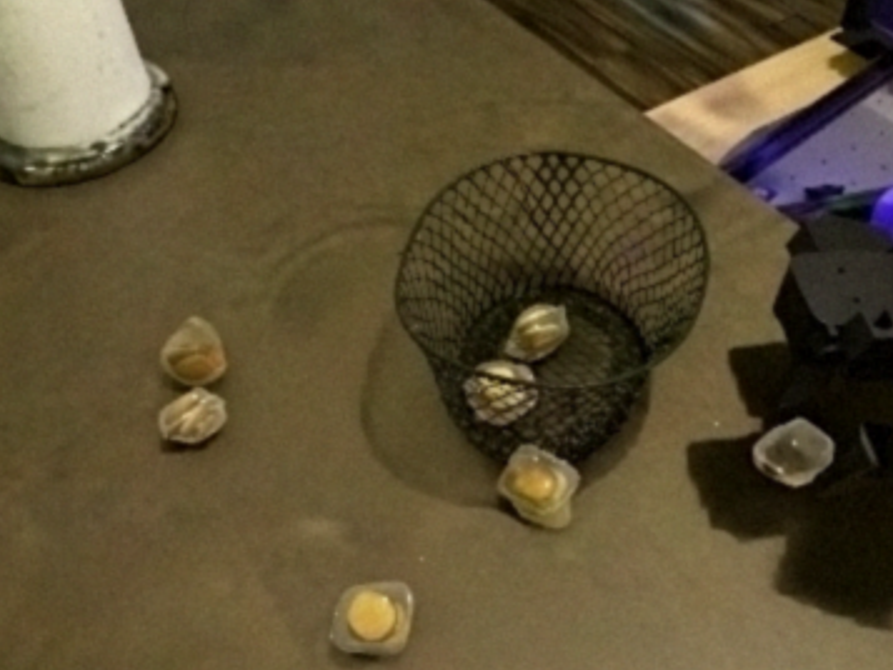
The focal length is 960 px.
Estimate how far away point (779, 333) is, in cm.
64.8
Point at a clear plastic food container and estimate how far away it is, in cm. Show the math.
Location: (781, 458)
Edges: (769, 477), (818, 427)
Span in the image = √((818 − 769)² + (477 − 427)²) = 70 px
Real span ≈ 4.0 cm
Depth = focal length × real span / span in the image = 960 × 4.0 / 70 = 54.9 cm
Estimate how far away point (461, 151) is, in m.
0.799
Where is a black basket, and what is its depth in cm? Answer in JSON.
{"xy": [636, 373], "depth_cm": 49.8}
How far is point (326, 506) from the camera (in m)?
0.583
